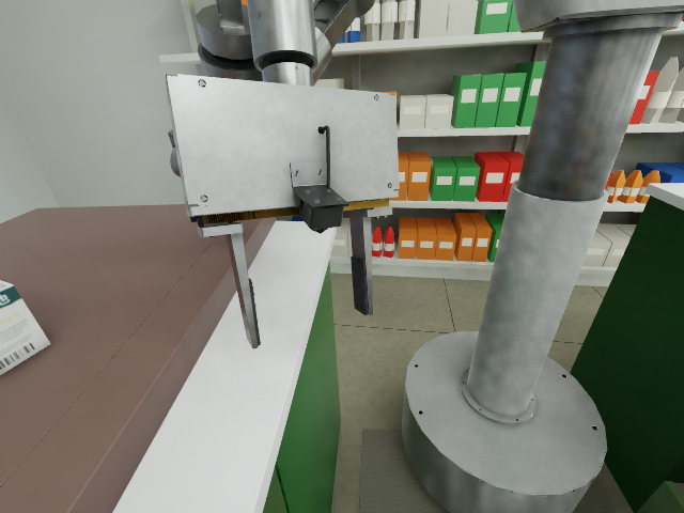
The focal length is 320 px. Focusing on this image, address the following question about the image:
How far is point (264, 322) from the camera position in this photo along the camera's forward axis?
41.2cm

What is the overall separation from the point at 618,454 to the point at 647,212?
2.306ft

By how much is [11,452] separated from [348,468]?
3.154 ft

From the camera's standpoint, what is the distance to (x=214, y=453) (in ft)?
0.882

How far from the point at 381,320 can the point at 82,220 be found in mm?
1258

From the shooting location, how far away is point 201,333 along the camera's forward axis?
1.218ft

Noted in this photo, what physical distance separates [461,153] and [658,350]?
1348mm

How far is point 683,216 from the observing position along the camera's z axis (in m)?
0.740

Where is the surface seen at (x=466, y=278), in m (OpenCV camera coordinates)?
(0.734, 0.129, 1.866)

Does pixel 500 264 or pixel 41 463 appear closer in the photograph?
pixel 41 463

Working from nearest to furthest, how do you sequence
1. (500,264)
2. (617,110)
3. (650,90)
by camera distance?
(617,110) < (500,264) < (650,90)

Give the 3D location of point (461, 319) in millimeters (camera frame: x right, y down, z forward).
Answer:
(594, 311, 1576)

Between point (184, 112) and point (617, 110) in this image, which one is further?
point (617, 110)

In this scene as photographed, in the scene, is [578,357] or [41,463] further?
[578,357]

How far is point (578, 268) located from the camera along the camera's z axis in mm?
621

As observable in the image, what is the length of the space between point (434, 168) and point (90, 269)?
4.936 ft

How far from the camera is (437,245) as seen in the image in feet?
5.910

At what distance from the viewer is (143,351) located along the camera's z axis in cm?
31.9

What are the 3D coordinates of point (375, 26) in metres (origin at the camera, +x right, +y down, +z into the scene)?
(0.145, -0.993, 1.364)

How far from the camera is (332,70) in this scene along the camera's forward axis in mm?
1742

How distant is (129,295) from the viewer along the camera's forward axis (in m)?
0.406

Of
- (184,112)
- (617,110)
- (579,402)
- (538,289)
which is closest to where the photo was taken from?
(184,112)

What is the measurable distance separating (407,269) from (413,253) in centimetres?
10.9
